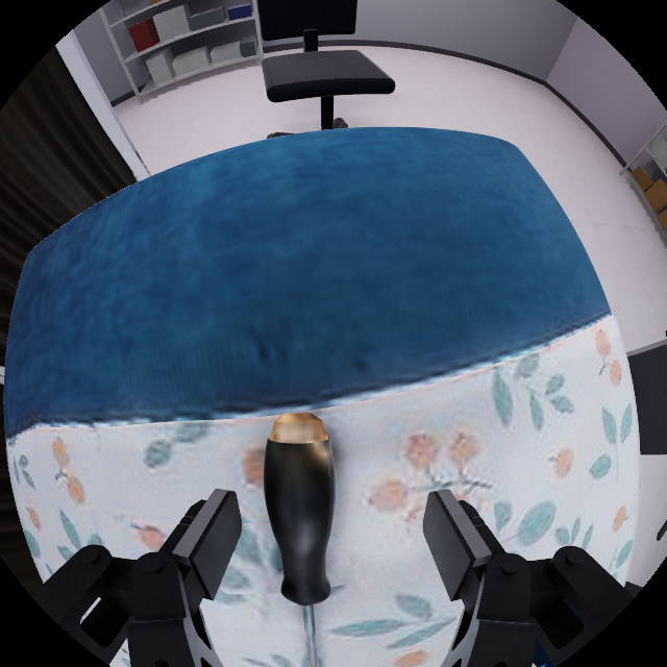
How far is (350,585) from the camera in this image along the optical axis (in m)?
0.108

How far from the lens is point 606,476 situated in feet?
0.390

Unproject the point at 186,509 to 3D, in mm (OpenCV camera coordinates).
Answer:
(-83, 99, 118)

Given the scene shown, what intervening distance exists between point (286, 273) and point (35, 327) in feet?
0.801

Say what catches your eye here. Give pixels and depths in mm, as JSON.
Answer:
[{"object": "black handled screwdriver", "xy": [305, 441], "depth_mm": 103}, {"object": "office chair", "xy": [316, 67], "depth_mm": 687}]

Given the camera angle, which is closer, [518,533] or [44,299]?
[518,533]

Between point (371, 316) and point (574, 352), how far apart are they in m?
0.156

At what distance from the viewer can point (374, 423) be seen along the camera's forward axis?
135 mm

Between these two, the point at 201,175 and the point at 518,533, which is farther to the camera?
the point at 201,175

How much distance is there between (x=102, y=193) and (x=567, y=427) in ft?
2.752

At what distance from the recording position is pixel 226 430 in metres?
0.132

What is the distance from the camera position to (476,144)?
204 mm

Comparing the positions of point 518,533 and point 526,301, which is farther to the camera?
point 526,301

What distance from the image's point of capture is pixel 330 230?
167 mm

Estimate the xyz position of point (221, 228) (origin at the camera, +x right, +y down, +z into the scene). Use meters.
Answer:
(-0.076, -0.071, 0.167)

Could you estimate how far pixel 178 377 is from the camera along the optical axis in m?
0.140

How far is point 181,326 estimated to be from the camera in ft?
0.485
